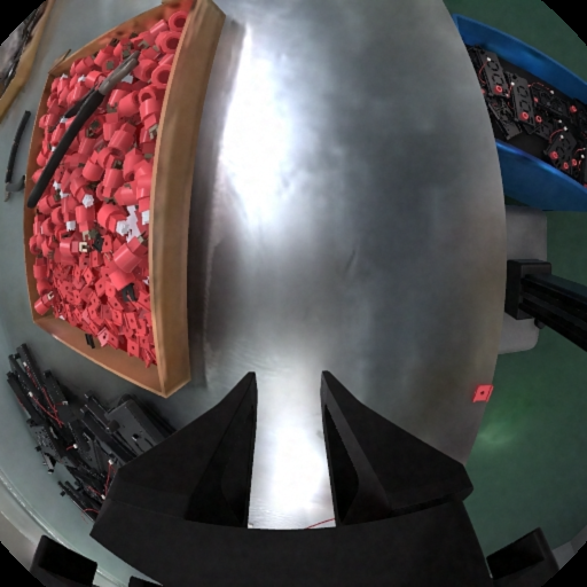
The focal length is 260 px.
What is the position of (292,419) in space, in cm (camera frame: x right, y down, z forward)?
(0.0, 9.7, 18.9)

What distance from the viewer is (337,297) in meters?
0.16

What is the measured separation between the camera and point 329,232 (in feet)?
0.49

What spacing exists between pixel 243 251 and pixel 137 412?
18.3 centimetres

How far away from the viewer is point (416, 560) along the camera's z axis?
2.3 centimetres

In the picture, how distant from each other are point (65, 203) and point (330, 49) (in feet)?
0.77

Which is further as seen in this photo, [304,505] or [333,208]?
[304,505]

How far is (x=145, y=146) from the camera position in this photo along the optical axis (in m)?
0.14

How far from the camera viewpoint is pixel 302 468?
20.3cm

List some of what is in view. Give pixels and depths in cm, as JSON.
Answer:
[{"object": "black plastic housing", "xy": [123, 417], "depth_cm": 20.2}, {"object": "fan housing", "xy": [68, 416], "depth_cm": 22.5}, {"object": "black handled cutting pliers", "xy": [92, 103], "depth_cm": 11.9}, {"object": "red socket", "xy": [131, 107], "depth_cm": 12.8}]

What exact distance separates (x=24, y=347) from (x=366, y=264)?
0.55 meters

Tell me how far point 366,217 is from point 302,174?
45mm

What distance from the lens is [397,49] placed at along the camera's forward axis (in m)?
0.11

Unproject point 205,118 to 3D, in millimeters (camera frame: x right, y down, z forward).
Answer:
(-61, -121, 148)

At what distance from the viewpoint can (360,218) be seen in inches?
5.71

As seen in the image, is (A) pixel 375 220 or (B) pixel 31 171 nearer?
(A) pixel 375 220

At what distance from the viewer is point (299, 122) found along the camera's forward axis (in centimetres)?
13.8
